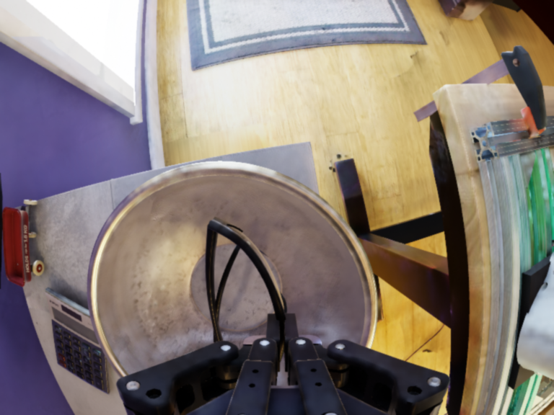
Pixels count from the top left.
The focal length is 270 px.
Has the silver calculator seen at (x=89, y=364) got more than 10 centimetres of space between it and the camera? (Y/N) Answer: Y
depth from camera for the red wagon seen at (x=15, y=251)
I need it in cm. No need to be exact. Answer: 23 centimetres
Estimate depth: point (x=211, y=28). I need it in cm. No need to be exact. Answer: 100 centimetres
